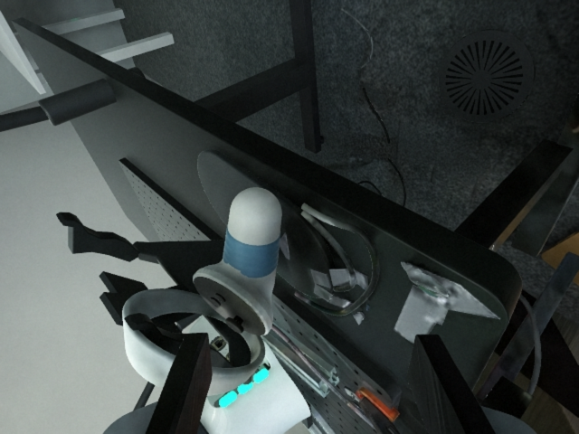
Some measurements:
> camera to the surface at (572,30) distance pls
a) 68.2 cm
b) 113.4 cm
a)
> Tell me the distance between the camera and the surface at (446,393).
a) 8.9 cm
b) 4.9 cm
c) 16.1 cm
a)
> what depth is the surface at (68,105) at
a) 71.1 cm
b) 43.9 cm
b)
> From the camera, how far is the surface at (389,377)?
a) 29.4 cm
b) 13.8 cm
a)
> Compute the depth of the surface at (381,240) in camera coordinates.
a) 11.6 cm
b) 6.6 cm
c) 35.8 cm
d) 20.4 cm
d)
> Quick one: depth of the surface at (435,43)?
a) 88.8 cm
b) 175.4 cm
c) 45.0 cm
a)
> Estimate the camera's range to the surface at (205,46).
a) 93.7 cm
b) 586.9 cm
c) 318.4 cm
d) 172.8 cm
d)
